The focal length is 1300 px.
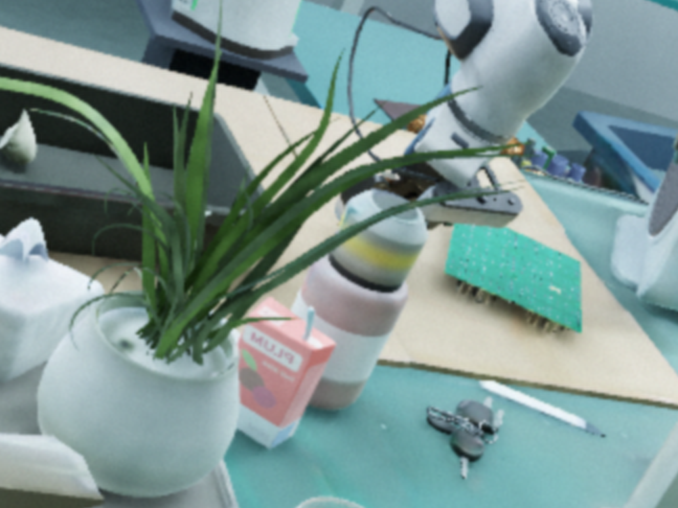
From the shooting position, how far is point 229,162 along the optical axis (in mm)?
1407

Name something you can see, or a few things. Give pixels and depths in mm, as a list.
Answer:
- white plant pot (101,387): 807 mm
- green circuit board (503,272): 1546 mm

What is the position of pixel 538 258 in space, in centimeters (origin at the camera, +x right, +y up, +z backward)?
(25.1, -0.5, -162.9)

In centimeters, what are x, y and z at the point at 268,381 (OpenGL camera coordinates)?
(-5.8, -10.6, -108.8)

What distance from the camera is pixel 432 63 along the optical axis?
2.699m

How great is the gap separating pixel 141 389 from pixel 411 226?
1.252ft

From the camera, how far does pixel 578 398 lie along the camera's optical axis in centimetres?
140.9

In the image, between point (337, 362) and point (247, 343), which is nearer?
point (247, 343)

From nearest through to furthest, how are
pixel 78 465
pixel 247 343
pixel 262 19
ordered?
pixel 78 465
pixel 247 343
pixel 262 19

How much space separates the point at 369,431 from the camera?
1.192 meters

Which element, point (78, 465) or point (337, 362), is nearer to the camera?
point (78, 465)

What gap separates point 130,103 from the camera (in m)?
1.426

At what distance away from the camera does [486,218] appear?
53.39 inches

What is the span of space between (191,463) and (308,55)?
1.676m

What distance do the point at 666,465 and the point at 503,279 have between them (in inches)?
15.74

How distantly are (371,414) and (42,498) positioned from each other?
693 millimetres

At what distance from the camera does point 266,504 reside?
1.043 metres

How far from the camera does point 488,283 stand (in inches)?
59.20
